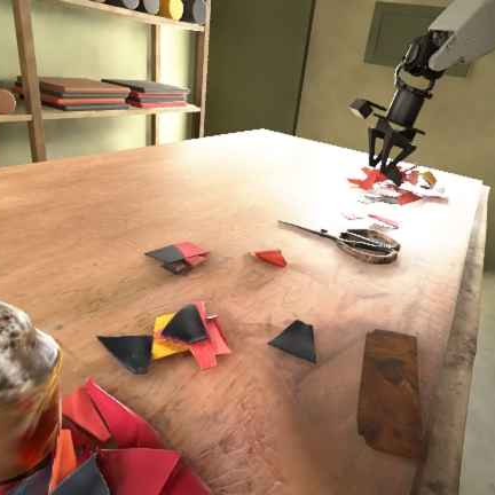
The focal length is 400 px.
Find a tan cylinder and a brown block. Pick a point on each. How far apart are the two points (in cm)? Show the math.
Tan cylinder: pixel (2, 367), depth ≈ 23.3 cm
Brown block: pixel (394, 407), depth ≈ 37.9 cm
Difference in the image plane ≈ 28.4 cm
Depth difference = 37.9 - 23.3 = 14.6 cm
Distance = sqrt(difference in the image plane^2 + depth difference^2) = sqrt(28.4^2 + 14.6^2) = 31.9 cm
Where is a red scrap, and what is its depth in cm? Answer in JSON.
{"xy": [87, 416], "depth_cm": 32.4}
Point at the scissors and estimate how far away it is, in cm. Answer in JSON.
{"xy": [384, 259], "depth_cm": 66.2}
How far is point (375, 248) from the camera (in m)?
0.712
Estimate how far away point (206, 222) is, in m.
0.723
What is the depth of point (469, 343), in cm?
52.9
